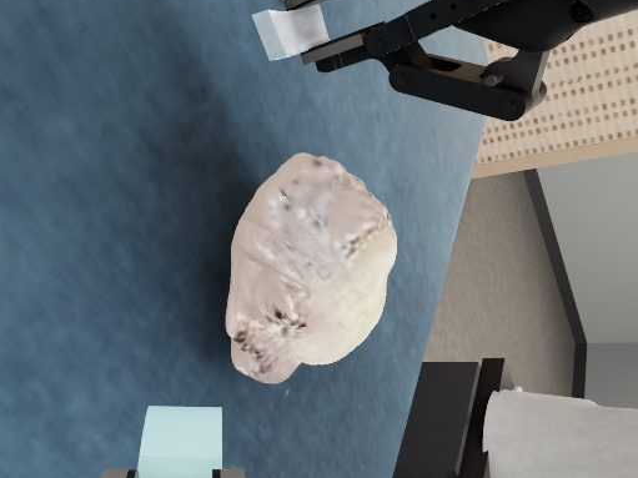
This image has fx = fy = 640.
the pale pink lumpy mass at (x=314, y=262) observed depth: 30.8 cm.
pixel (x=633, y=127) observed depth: 128.2 cm.
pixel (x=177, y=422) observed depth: 15.2 cm.
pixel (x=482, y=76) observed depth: 27.7 cm.
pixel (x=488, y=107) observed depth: 27.3 cm.
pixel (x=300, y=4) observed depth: 30.2 cm.
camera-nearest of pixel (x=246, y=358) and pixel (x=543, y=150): Pixel (x=246, y=358).
